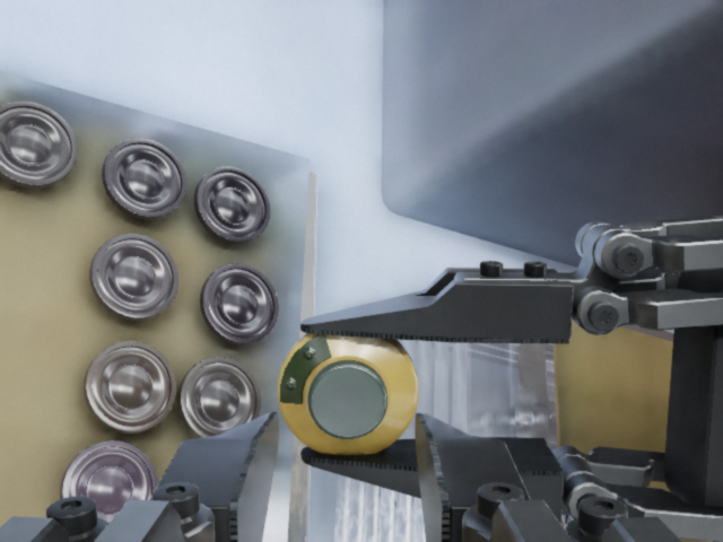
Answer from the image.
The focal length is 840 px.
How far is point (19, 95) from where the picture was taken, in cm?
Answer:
~31.8 cm
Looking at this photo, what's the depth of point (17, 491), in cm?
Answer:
~27.9 cm
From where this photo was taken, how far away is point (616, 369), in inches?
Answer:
~13.7 in
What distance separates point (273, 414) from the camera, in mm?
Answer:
~171 mm
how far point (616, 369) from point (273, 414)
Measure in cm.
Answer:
~21.5 cm
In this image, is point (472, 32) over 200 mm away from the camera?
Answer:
yep
